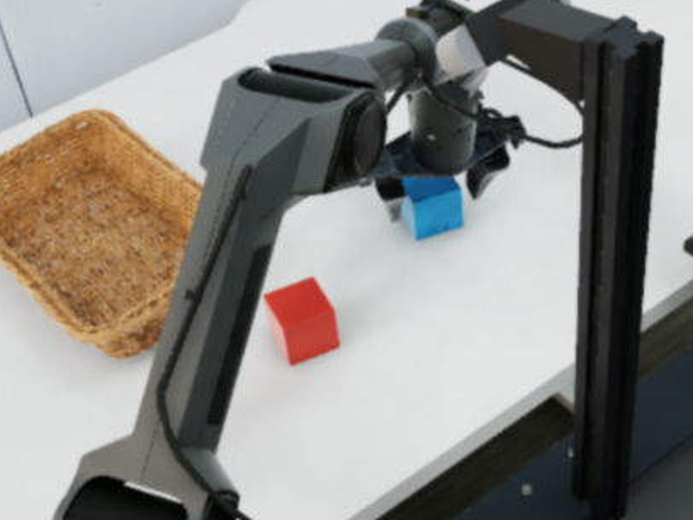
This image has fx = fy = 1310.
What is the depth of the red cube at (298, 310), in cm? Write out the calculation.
True size ≈ 6.8 cm
Edge pixels: (288, 285), (316, 356)
Size in pixels = sqrt((316 - 288)^2 + (356 - 285)^2) = 76 px
Distance from the camera = focal length * true size / size in pixels = 1310 * 6.8 / 76 = 117.2 cm
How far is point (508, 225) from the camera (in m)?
1.29
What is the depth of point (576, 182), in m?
1.33
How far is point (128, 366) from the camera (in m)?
1.18
